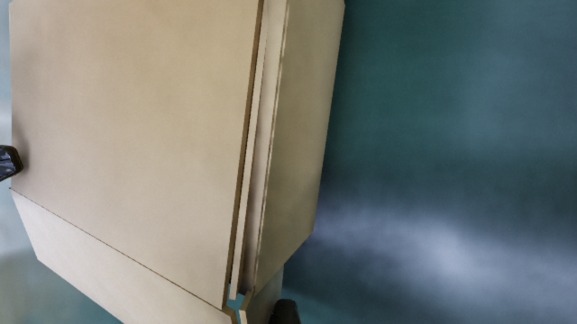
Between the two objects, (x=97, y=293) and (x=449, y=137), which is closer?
(x=449, y=137)

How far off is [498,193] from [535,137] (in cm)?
2.2

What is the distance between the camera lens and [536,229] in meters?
0.07

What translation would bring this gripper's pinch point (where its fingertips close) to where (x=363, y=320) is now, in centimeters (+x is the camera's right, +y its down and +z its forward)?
(3.7, 1.5, 1.4)

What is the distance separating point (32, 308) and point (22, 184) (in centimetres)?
31.8

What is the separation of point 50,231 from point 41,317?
0.982 feet

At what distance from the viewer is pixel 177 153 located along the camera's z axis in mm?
61

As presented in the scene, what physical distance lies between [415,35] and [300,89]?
60 mm

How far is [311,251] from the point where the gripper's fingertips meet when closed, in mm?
31

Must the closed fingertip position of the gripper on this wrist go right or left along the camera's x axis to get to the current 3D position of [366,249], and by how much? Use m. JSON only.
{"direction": "right", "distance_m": 0.038}

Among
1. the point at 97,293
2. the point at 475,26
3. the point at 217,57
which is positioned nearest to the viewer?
the point at 217,57

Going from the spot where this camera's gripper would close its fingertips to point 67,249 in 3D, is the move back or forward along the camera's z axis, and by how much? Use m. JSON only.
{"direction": "forward", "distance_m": 0.022}

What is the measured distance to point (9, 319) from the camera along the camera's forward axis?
0.33m

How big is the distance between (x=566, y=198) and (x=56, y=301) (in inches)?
17.36

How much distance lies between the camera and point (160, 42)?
2.57 inches

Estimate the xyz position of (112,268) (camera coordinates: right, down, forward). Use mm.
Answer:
(-71, 43, 83)

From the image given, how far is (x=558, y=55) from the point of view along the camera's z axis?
68mm

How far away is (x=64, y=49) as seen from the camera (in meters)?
0.09

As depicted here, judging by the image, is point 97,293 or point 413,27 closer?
point 413,27

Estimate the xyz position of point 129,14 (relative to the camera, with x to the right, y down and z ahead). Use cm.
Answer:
(-5.6, -5.2, 7.3)

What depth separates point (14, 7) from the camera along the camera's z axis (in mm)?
117

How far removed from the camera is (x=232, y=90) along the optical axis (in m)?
0.05

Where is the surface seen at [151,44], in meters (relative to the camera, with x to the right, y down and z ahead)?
(-0.045, -0.038, 0.067)

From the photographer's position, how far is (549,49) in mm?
69

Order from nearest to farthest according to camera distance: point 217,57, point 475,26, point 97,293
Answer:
point 217,57 < point 475,26 < point 97,293

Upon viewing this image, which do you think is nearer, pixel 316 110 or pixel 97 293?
pixel 316 110
